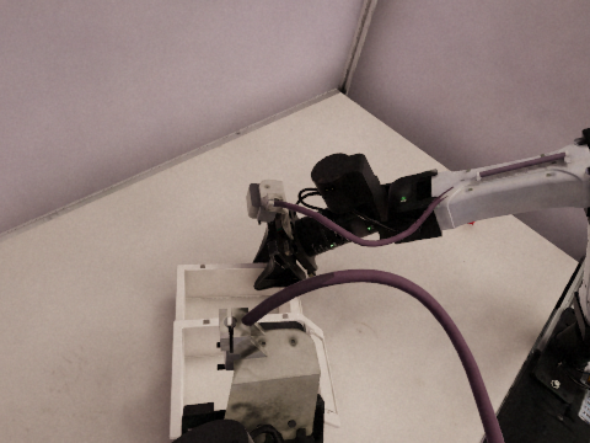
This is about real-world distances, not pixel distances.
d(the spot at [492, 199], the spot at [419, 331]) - 30.4 cm
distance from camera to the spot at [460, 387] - 66.1 cm
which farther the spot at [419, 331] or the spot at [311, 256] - the spot at [419, 331]
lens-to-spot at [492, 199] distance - 49.4 cm
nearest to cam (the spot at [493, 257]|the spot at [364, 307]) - the spot at [364, 307]
